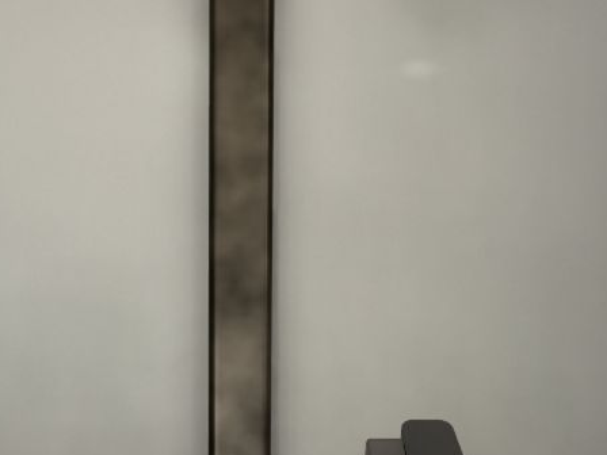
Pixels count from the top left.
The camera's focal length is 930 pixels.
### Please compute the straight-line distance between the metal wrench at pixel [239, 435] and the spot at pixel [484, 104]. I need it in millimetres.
71 mm

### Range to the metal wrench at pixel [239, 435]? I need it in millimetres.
164 mm

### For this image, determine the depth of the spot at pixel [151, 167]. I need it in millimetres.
163 mm

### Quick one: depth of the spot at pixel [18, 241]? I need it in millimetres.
164 mm

